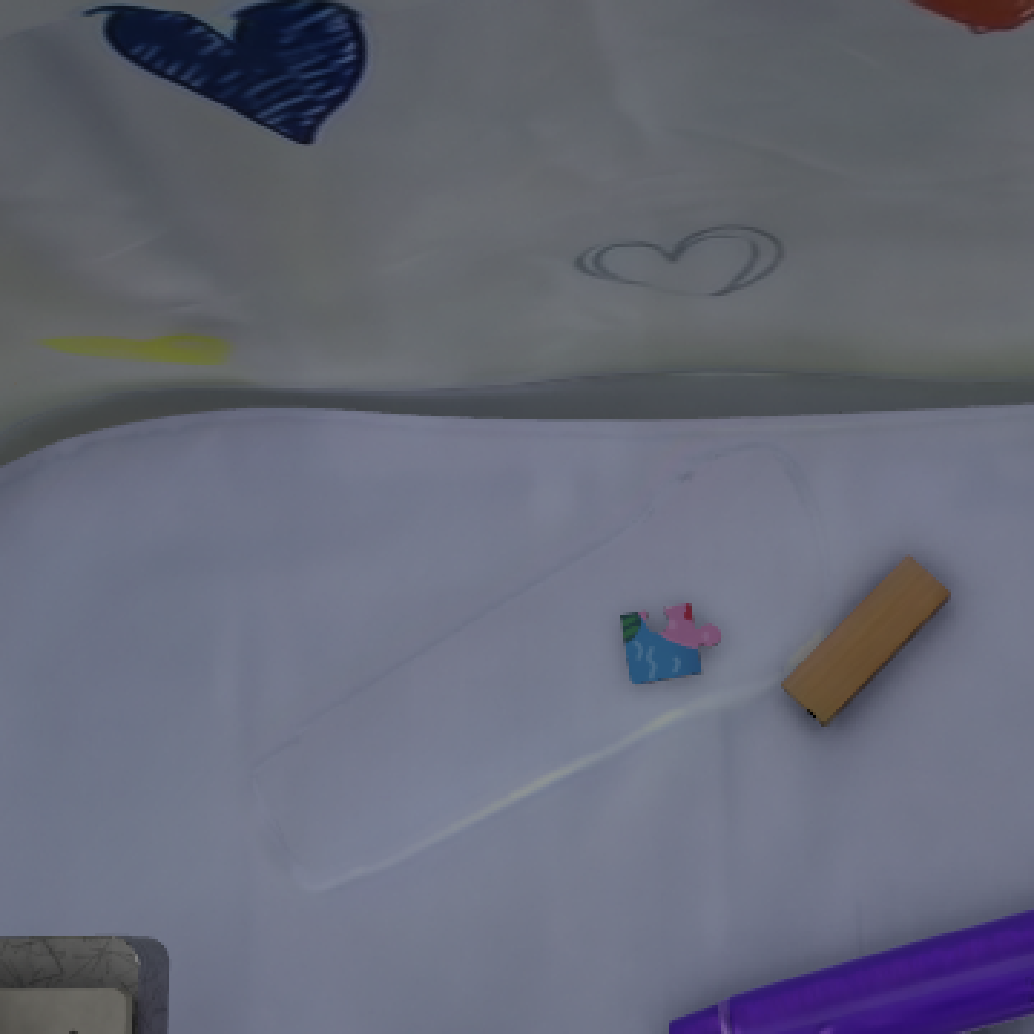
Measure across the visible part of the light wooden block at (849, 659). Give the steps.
Actual size ≈ 7.6 cm
Endpoints: (801, 707), (933, 576)
Size in pixels = sqrt((933 - 801)^2 + (707 - 576)^2) = 186 px
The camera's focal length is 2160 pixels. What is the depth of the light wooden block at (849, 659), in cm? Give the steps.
Depth = focal length * actual size / size in pixels = 2160 * 7.6 / 186 = 88.3 cm
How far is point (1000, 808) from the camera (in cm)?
87.3
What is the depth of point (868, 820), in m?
0.878
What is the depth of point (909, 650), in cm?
89.1
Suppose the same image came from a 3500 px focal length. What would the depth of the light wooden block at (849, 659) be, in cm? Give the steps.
Depth = focal length * actual size / size in pixels = 3500 * 7.6 / 186 = 143.0 cm
